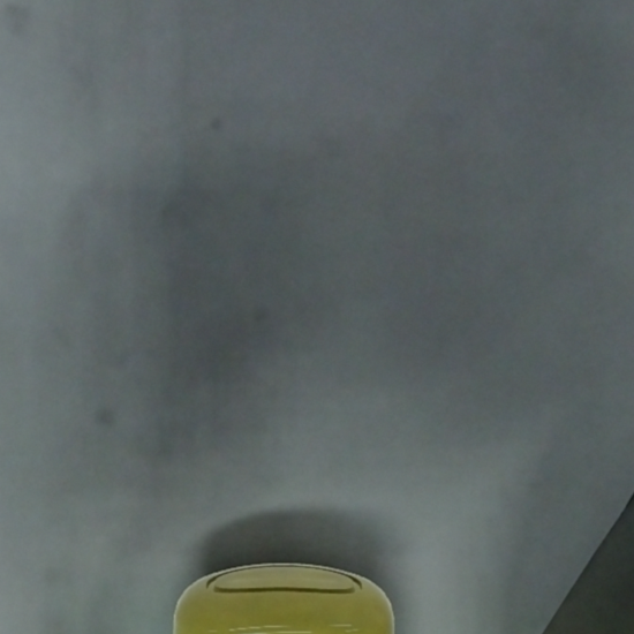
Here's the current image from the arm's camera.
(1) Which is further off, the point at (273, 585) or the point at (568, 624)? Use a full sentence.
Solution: Between the point at (273, 585) and the point at (568, 624), the more distant from the lens is the point at (273, 585).
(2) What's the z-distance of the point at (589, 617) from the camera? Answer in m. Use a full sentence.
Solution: As far as I can tell, the point at (589, 617) is 0.061 m from the camera.
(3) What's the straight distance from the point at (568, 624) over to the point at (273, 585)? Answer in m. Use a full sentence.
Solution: The direct distance between the point at (568, 624) and the point at (273, 585) works out to 0.040 m.
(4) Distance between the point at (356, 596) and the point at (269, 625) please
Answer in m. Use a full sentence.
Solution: Going straight from the point at (356, 596) to the point at (269, 625) covers 0.010 m.
